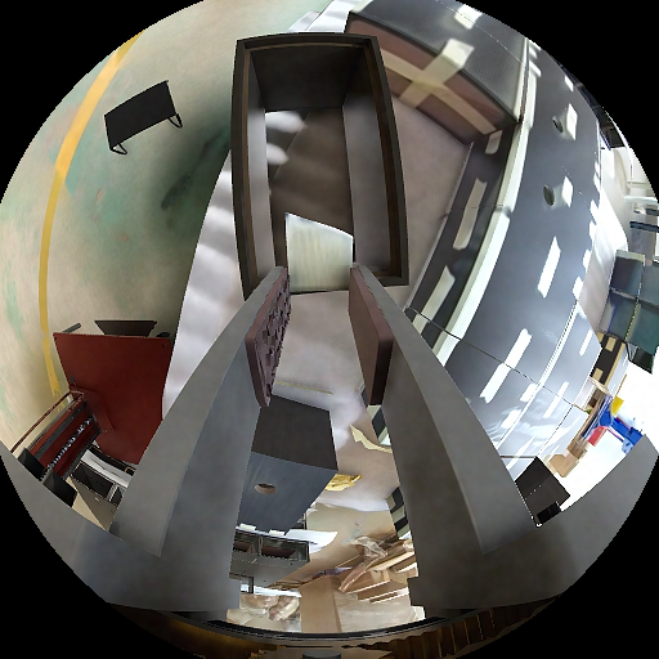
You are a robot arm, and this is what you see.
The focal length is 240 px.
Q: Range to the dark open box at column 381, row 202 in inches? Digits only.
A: 6.1
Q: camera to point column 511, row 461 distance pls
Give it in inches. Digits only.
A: 12.2
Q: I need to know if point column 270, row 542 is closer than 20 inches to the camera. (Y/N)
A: N
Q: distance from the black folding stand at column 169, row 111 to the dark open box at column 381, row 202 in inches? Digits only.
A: 26.5
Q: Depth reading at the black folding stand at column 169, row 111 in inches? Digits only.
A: 13.4
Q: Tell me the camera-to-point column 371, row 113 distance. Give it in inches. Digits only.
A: 5.2
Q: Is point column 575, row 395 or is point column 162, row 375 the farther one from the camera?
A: point column 162, row 375
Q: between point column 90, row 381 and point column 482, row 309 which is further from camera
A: point column 90, row 381
